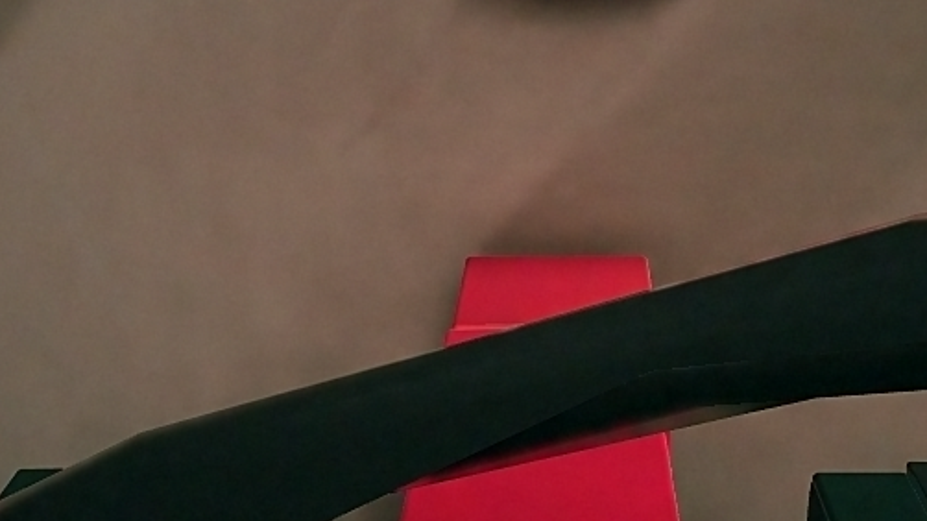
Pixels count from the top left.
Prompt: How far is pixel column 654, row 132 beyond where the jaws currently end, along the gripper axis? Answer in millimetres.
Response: 102

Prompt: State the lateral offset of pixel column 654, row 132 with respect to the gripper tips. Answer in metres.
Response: right 0.025

